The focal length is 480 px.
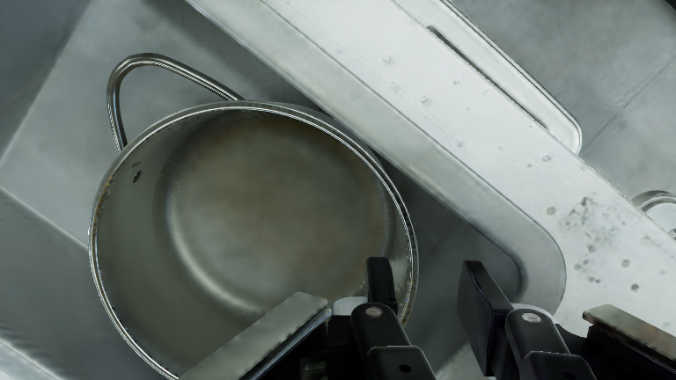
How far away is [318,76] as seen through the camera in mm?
162

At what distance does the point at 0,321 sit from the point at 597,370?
8.77 inches

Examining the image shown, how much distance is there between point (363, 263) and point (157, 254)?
0.10m

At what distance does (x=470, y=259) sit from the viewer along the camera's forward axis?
219 millimetres

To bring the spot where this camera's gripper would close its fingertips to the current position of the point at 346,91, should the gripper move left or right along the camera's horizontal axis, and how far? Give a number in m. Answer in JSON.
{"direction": "left", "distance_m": 0.027}

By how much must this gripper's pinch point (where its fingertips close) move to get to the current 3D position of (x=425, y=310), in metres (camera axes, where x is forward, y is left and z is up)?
(0.052, -0.011, -0.024)

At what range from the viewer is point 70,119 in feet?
0.79

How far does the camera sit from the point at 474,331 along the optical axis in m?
0.15

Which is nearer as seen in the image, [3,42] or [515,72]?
[3,42]

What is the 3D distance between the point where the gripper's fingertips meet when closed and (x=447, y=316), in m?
0.04

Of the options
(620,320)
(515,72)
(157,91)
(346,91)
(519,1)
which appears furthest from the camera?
(519,1)

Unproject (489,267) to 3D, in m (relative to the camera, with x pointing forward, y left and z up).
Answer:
(0.203, -0.064, -0.033)

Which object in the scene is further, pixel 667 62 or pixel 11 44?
pixel 667 62

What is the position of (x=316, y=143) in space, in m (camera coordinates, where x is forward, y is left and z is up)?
(0.234, 0.010, 0.022)

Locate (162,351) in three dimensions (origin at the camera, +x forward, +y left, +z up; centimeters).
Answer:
(20.9, 7.6, -7.0)

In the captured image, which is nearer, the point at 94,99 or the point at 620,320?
the point at 620,320

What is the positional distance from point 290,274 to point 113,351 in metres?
0.09

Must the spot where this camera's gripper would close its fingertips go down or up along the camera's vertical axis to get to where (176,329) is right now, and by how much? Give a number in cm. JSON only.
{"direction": "down", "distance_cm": 3.2}

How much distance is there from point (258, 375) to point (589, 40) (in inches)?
28.91

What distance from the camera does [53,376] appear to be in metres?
0.20

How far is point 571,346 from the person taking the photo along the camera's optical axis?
123mm

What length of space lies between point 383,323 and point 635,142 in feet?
2.42

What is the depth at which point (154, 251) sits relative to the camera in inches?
9.23

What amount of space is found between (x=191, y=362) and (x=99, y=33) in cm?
16.0

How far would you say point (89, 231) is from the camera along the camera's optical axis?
7.40 inches

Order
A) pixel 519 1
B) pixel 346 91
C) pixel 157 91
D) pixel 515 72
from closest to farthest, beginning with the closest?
pixel 346 91, pixel 157 91, pixel 515 72, pixel 519 1

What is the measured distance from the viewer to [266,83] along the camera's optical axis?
0.759 feet
